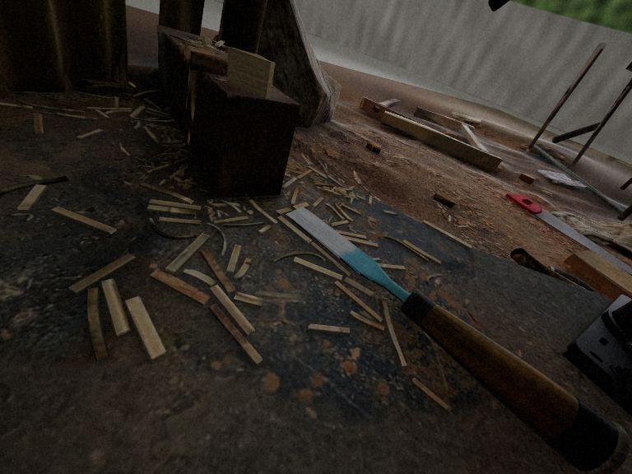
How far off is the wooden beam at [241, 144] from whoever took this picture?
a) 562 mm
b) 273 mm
b) 273 mm
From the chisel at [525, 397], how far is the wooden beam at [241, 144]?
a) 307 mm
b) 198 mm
a) 307 mm
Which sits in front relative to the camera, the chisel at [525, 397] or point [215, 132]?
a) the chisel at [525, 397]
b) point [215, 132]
a) the chisel at [525, 397]
